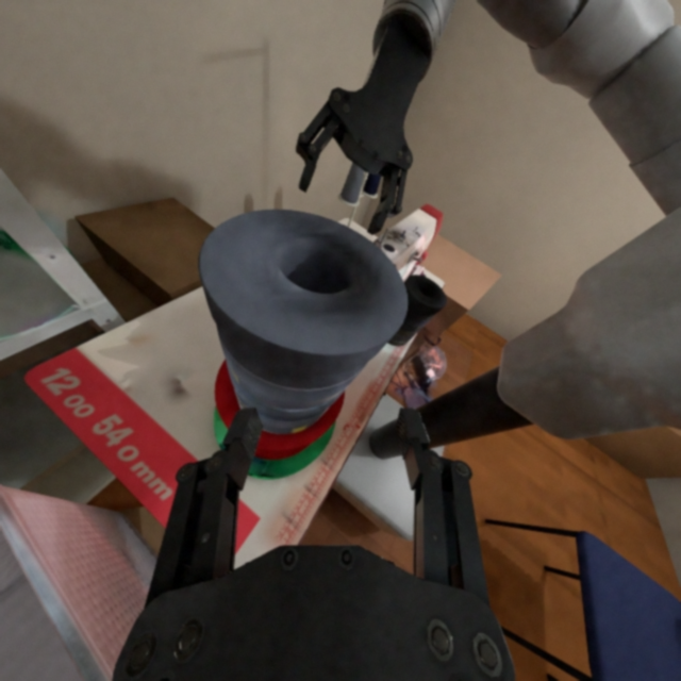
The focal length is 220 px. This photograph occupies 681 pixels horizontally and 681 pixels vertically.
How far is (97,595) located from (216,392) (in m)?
0.182

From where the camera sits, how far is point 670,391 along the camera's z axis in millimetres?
226

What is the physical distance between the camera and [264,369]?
0.124 metres

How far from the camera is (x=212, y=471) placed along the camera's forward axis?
83mm

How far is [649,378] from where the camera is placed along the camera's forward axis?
0.229 m

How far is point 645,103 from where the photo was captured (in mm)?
301

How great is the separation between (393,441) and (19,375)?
1.206 meters

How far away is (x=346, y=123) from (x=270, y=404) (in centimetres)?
24.4

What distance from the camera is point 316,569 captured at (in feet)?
0.197

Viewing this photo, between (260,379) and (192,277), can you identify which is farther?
(192,277)

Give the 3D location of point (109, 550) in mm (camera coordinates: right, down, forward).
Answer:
(-258, 234, 240)

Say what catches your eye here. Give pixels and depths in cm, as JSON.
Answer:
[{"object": "blue chair", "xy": [631, 635], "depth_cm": 67.6}, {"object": "grey thread cone", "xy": [348, 192], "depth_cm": 75.5}, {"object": "grey tape roll", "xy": [275, 273], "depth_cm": 12.0}]

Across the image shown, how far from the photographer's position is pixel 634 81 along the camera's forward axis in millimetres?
296

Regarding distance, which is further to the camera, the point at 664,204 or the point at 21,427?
the point at 21,427

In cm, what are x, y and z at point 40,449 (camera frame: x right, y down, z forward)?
(-81.1, 29.5, 58.4)

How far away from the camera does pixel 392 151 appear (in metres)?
0.201

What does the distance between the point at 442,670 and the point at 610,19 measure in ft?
1.843
